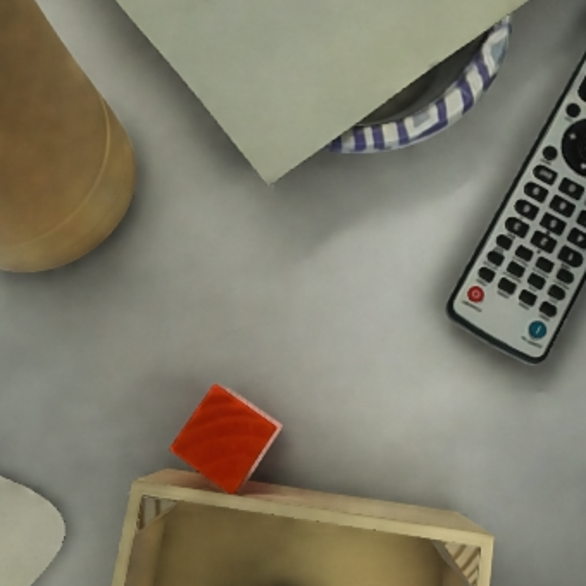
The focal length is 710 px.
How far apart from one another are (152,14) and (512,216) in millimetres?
185

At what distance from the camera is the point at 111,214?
32.3 cm

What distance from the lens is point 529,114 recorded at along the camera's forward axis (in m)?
0.346

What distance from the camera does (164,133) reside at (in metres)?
0.348

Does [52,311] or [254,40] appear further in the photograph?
[52,311]

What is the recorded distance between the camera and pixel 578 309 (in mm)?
329

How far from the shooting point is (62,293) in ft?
1.098

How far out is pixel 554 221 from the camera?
31.4 cm

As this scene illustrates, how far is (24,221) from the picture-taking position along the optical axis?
0.270 metres

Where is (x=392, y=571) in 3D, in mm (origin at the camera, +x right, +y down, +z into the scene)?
(43, 119, 307)

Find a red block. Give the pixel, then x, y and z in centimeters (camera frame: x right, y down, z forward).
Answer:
(216, 426), at (-2.8, 4.9, 26.4)

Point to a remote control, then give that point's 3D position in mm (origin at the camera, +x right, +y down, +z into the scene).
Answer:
(571, 164), at (130, -60, 318)

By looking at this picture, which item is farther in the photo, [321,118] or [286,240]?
[286,240]

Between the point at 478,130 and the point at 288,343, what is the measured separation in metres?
0.142

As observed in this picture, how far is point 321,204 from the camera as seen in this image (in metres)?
0.340

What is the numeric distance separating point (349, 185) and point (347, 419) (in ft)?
0.367

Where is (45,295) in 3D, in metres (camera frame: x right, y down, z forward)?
(-0.114, 0.001, 0.335)

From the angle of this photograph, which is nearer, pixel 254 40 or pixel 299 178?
pixel 254 40

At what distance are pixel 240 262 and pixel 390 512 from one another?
13.2cm
